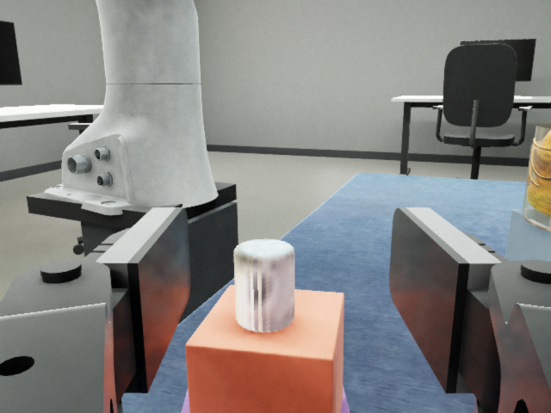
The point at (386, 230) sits 51 centimetres from the camera.
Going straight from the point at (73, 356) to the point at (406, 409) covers 23 centimetres.
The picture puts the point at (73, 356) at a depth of 3 centimetres.
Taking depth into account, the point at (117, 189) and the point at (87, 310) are 53 centimetres apart.
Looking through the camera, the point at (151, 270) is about 8 centimetres away.
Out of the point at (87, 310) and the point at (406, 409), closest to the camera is the point at (87, 310).
